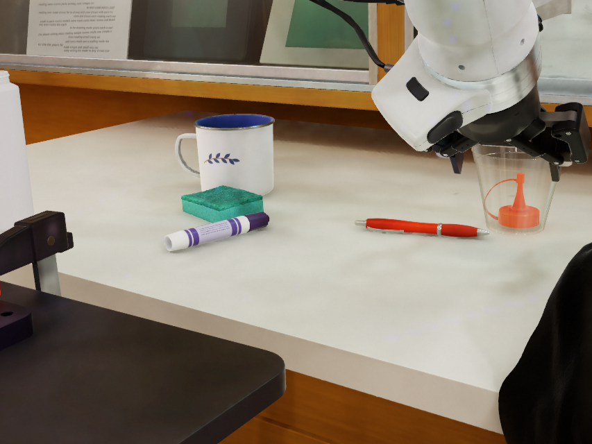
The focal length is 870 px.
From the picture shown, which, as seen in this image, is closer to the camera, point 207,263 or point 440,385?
point 440,385

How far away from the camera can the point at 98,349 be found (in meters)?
0.458

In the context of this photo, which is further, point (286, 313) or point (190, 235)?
point (190, 235)

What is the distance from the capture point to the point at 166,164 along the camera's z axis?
122.4cm

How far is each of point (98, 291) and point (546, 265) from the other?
40.2 cm

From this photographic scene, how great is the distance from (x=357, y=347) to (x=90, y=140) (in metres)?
0.898

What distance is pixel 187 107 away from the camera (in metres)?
1.689

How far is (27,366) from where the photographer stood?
0.441 m

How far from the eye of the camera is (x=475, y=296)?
2.332ft

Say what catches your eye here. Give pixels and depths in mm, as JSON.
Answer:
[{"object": "white bottle", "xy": [7, 166], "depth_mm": 910}, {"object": "red pen", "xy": [412, 227], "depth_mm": 872}]

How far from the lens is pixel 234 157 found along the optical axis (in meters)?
1.005

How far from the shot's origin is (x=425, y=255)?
812 millimetres

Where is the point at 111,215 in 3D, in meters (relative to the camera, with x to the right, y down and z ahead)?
(-0.208, -0.007, 0.979)

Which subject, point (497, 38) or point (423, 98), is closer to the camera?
point (497, 38)

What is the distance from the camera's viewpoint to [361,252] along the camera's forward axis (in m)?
0.826

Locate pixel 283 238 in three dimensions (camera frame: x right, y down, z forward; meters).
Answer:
(-0.013, 0.017, 0.875)

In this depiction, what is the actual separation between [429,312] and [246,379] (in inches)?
11.52

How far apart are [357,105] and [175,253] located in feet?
1.395
